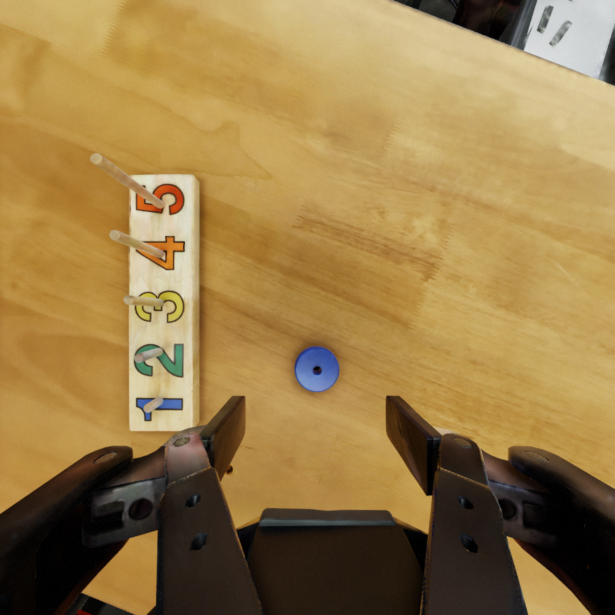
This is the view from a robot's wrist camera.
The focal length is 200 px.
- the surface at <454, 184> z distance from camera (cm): 18.0
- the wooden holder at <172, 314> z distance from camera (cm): 16.9
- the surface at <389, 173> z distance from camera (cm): 18.0
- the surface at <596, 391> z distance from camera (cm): 17.8
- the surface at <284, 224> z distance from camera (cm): 18.0
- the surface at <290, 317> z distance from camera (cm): 18.0
